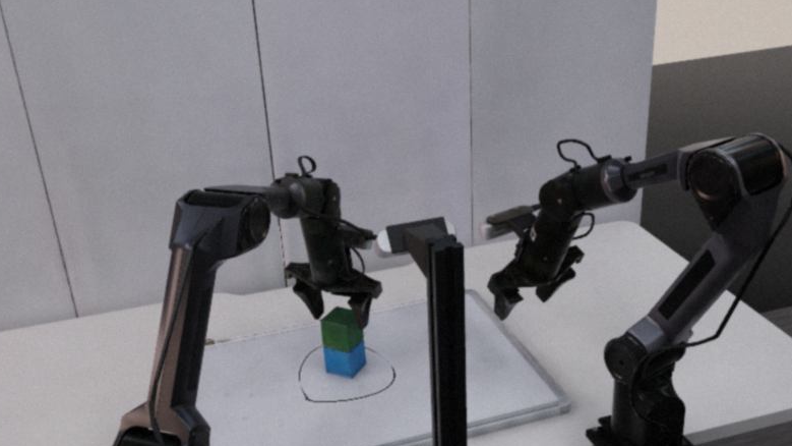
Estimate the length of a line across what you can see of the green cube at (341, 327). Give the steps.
Real size ≈ 6.9 cm
Opposite edges: (336, 350), (347, 308)
Size in pixels = √((347 - 336)² + (350 - 308)²) = 43 px
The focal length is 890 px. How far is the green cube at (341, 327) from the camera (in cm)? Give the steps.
Depth = focal length · real size / size in pixels = 890 · 6.9 / 43 = 142.8 cm
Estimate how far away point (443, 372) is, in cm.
91.1
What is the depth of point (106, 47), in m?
1.518
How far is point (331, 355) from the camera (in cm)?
143.3
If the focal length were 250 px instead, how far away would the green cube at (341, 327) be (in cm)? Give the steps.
Depth = focal length · real size / size in pixels = 250 · 6.9 / 43 = 40.1 cm
